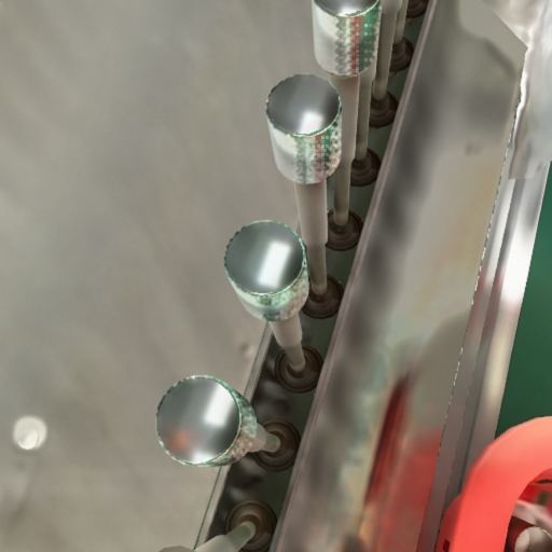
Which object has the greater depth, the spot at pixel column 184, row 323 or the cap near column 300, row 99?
the spot at pixel column 184, row 323
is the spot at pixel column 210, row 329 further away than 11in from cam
yep
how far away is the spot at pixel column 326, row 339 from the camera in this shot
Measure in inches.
approximately 16.5in
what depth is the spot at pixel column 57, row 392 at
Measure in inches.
approximately 15.2in
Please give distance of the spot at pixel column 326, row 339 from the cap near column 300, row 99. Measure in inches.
approximately 9.8in
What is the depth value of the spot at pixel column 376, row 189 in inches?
approximately 15.6in
